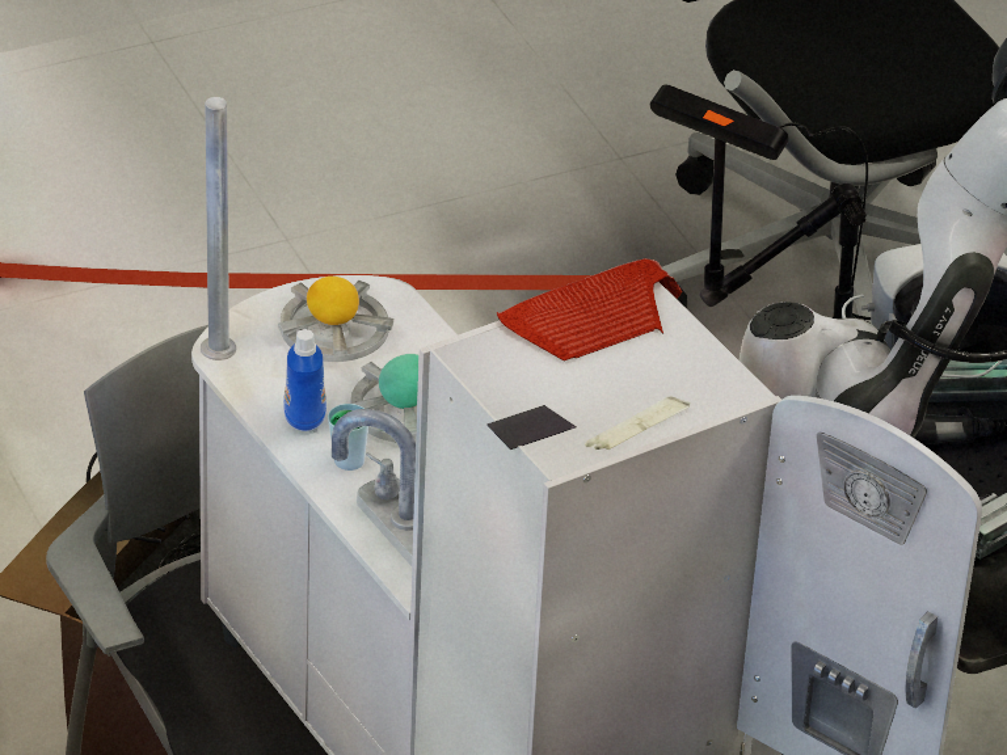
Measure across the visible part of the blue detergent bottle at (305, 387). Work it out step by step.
True size ≈ 4.7 cm
Endpoints: (284, 387), (324, 387)
Size in the image = 324 - 284 = 40 px
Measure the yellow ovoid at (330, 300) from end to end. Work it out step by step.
True size ≈ 6.3 cm
Endpoints: (306, 300), (358, 300)
Size in the image = 358 - 306 = 52 px
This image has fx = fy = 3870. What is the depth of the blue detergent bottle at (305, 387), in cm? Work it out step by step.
Depth = focal length * true size / size in the image = 3870 * 4.7 / 40 = 454.7 cm
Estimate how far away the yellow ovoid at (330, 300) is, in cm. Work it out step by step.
Depth = focal length * true size / size in the image = 3870 * 6.3 / 52 = 468.9 cm
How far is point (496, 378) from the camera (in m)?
4.039
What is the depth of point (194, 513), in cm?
530.4
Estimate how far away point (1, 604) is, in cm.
557.6
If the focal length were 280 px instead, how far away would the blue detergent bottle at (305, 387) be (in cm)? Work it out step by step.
Depth = focal length * true size / size in the image = 280 * 4.7 / 40 = 32.9 cm
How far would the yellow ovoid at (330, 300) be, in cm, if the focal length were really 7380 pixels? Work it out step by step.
Depth = focal length * true size / size in the image = 7380 * 6.3 / 52 = 894.1 cm
